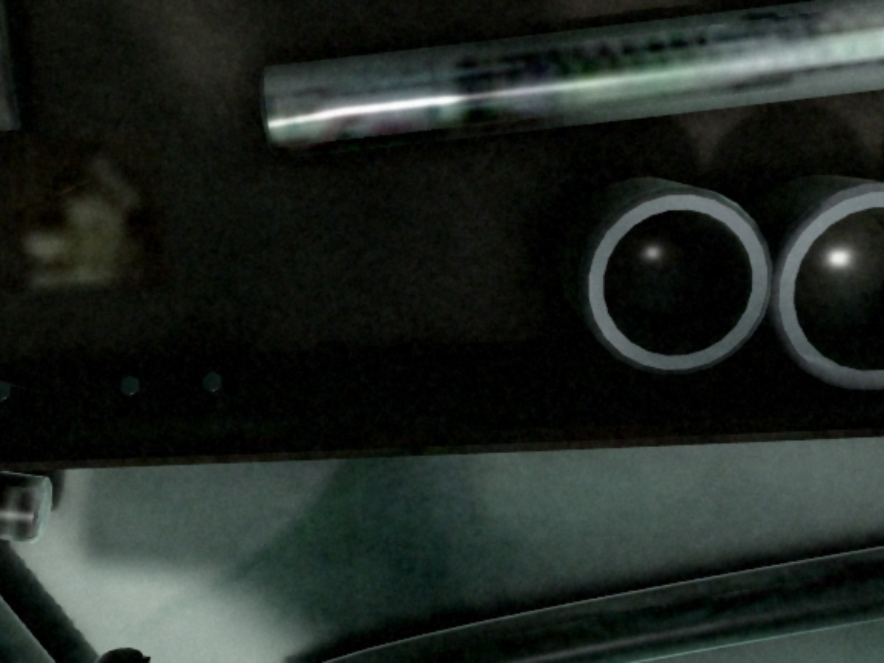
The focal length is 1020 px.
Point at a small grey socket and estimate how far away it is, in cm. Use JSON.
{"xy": [616, 258], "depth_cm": 14.6}
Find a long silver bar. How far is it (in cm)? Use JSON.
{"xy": [296, 114], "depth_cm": 14.6}
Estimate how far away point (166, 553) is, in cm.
17.9
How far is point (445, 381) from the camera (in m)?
0.148
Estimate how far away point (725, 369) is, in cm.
14.8
